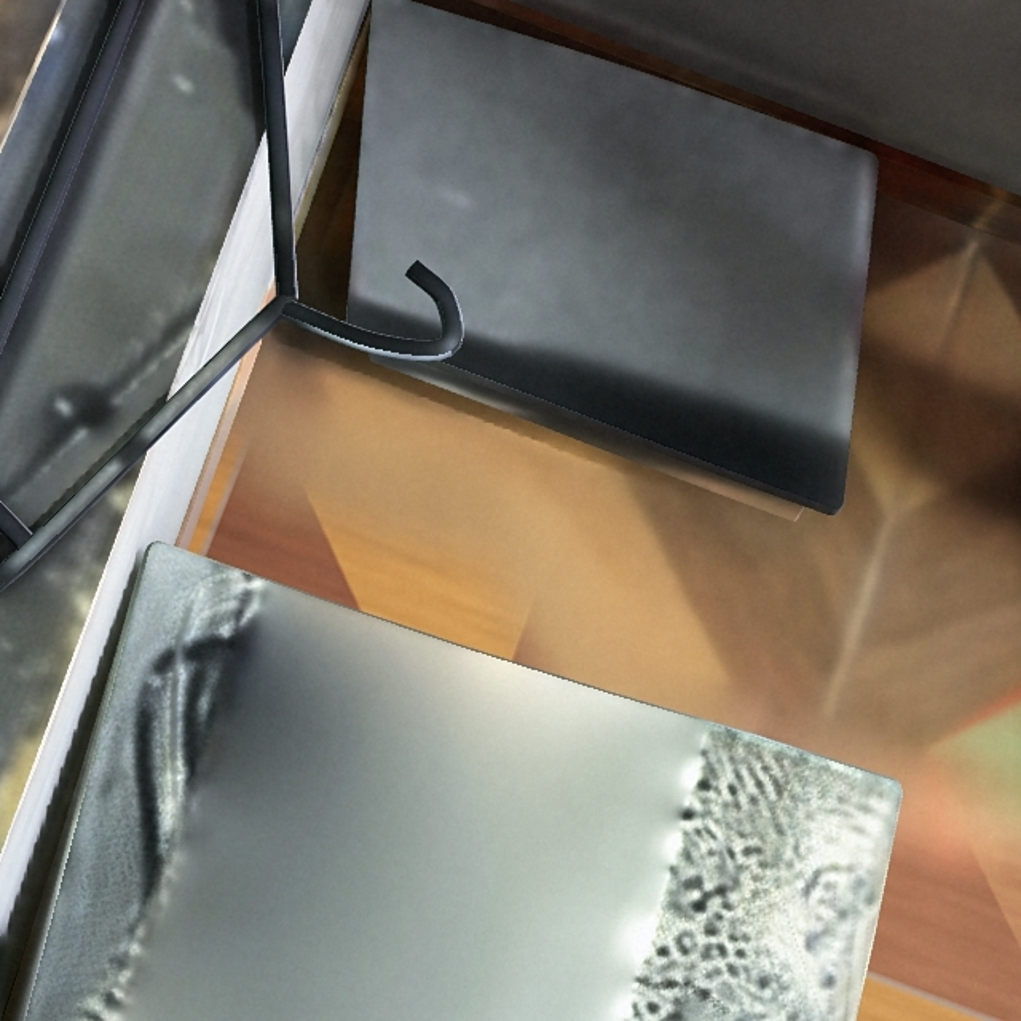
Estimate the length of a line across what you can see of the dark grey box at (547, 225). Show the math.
Real span ≈ 36.5 cm
Edge pixels: (358, 159), (861, 337)
Span in pixels = √((861 − 358)² + (337 − 159)²) = 534 px
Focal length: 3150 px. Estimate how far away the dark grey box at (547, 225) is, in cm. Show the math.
Depth = focal length × real span / span in pixels = 3150 × 36.5 / 534 = 215.3 cm
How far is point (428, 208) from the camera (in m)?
2.153
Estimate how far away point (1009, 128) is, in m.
2.146
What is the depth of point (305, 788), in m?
1.714
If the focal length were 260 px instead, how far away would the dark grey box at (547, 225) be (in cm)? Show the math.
Depth = focal length × real span / span in pixels = 260 × 36.5 / 534 = 17.8 cm
